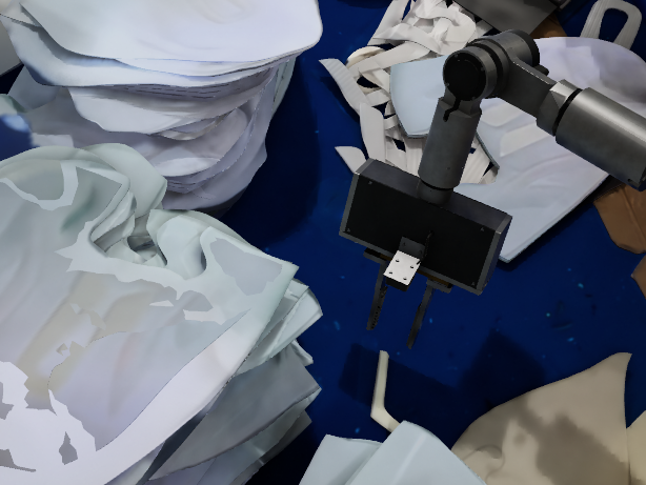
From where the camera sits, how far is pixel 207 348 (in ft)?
3.568

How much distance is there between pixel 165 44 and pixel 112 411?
0.501 metres

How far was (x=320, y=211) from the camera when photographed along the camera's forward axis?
141.1 centimetres

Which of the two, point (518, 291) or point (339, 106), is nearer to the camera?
point (518, 291)

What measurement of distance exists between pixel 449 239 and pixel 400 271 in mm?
60

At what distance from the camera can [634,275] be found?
1.352m

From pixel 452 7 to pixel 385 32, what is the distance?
9.7 centimetres

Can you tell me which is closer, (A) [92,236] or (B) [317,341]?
(A) [92,236]

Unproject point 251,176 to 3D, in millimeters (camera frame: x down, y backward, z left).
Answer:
(-78, -1390, 84)

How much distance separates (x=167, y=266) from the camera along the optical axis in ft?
3.868

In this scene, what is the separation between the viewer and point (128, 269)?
1.143m

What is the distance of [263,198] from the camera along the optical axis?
1.423 metres

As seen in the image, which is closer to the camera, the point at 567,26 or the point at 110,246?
the point at 110,246

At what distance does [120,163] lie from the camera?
3.939ft

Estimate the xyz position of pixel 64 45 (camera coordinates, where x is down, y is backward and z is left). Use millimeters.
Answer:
(-227, -1360, 298)

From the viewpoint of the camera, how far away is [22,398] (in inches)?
39.63

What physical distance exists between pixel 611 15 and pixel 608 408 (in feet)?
1.768
